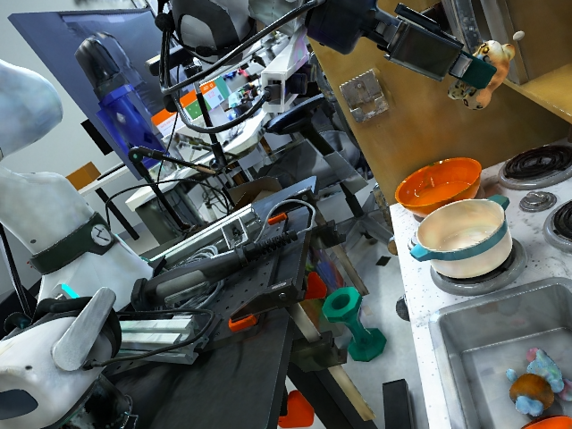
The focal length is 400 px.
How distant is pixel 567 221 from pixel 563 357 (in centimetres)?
18.8

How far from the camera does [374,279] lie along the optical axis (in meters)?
1.654

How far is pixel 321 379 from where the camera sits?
68.6cm

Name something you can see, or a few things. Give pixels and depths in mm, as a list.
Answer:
- black handheld controller (180,284): 596 mm
- cream pot (465,250): 533 mm
- leopard print toy (480,101): 370 mm

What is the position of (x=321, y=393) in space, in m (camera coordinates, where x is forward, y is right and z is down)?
(0.693, 0.061, 0.308)

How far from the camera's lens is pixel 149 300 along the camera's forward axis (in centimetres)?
60.1

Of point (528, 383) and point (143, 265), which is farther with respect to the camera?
point (143, 265)

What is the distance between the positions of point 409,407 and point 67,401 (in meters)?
0.912

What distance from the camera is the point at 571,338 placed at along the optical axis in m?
0.513

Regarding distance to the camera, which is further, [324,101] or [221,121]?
[324,101]

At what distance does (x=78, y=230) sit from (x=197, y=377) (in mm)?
300

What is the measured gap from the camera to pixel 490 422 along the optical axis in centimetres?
47.9

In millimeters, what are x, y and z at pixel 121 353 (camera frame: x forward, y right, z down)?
(577, -235, 199)

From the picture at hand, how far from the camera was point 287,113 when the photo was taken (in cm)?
147.3

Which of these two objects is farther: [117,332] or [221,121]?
[221,121]

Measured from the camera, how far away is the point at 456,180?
79.6cm

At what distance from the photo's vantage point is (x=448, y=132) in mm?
799

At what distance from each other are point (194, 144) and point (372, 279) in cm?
90.7
